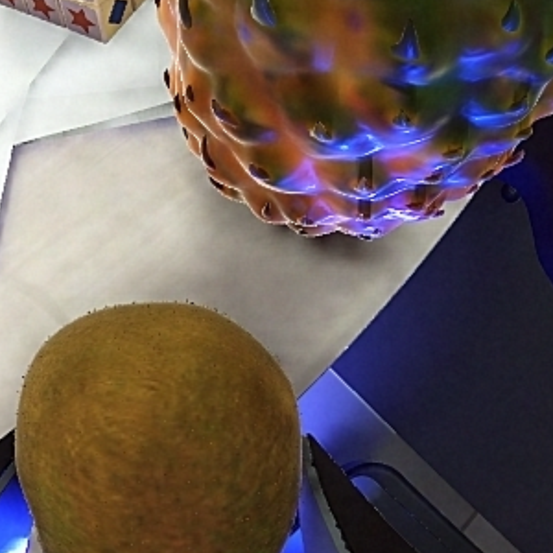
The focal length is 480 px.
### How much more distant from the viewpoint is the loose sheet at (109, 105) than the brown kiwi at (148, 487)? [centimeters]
7.6 centimetres

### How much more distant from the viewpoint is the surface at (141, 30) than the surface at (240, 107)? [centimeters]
7.2 centimetres

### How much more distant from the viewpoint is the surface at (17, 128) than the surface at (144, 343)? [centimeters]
5.8 centimetres

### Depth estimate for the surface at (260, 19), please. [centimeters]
5.7 centimetres

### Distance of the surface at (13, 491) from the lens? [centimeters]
7.6 centimetres

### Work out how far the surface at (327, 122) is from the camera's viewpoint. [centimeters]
7.1 centimetres

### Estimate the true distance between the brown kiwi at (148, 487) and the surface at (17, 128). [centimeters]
12.4 centimetres

